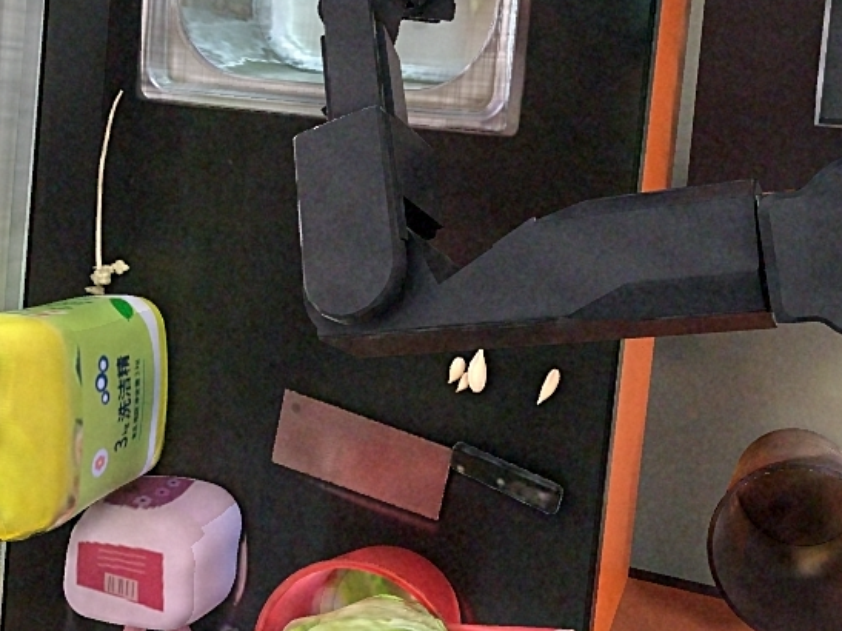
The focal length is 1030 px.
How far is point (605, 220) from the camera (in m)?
0.697
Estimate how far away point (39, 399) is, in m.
0.913
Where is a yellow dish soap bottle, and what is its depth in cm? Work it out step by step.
Pixel: (100, 413)
Edges: (26, 308), (62, 524)
Apparent size = √((62 - 26)² + (524 - 308)²) = 219 px
True size ≈ 20.1 cm
Depth = focal length × true size / apparent size = 1030 × 20.1 / 219 = 94.5 cm
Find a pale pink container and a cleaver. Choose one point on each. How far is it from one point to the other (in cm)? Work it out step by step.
Pale pink container: at (151, 565), depth ≈ 100.7 cm
Cleaver: at (325, 430), depth ≈ 104.1 cm
Difference across the image ≈ 20.8 cm
Depth difference = 104.1 - 100.7 = 3.4 cm
Straight-line distance = √(difference across the image² + depth difference²) = √(20.8² + 3.4²) = 21.1 cm
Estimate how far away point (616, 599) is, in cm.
150.9
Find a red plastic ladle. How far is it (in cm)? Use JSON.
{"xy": [391, 564], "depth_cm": 94.4}
